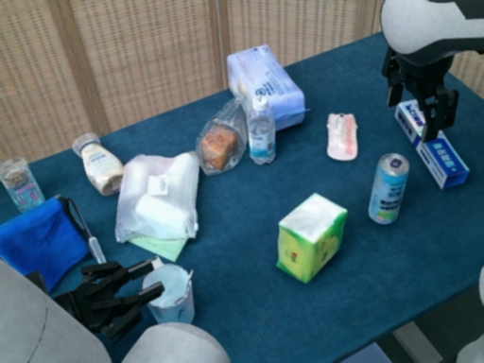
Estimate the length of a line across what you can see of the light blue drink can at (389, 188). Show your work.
True size ~ 5.5 cm
Endpoints: (373, 185), (403, 192)
Size in pixels = sqrt((403 - 373)**2 + (192 - 185)**2) = 31 px
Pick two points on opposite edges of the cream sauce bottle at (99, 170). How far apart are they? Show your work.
True size ~ 7.5 cm
Endpoints: (89, 180), (114, 156)
Size in pixels = sqrt((114 - 89)**2 + (180 - 156)**2) = 35 px
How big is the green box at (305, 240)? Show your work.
True size ~ 15.3 cm
Endpoints: (288, 273), (328, 199)
Size in pixels = sqrt((328 - 288)**2 + (273 - 199)**2) = 84 px
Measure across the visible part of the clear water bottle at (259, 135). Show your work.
True size ~ 5.4 cm
Endpoints: (248, 135), (275, 135)
Size in pixels = 275 - 248 = 27 px
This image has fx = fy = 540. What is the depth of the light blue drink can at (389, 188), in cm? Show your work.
Depth = focal length * true size / size in pixels = 540 * 5.5 / 31 = 95.8 cm
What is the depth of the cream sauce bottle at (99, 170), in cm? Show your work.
Depth = focal length * true size / size in pixels = 540 * 7.5 / 35 = 115.7 cm
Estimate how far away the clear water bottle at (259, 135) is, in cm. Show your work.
Depth = focal length * true size / size in pixels = 540 * 5.4 / 27 = 108.0 cm
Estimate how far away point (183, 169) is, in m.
1.112
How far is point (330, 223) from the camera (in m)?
0.911
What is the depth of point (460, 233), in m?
1.029
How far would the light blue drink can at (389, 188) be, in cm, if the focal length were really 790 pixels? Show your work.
Depth = focal length * true size / size in pixels = 790 * 5.5 / 31 = 140.2 cm
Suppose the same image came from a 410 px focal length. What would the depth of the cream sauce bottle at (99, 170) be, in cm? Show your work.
Depth = focal length * true size / size in pixels = 410 * 7.5 / 35 = 87.9 cm
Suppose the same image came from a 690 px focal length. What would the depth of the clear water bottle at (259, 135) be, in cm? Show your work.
Depth = focal length * true size / size in pixels = 690 * 5.4 / 27 = 138.0 cm
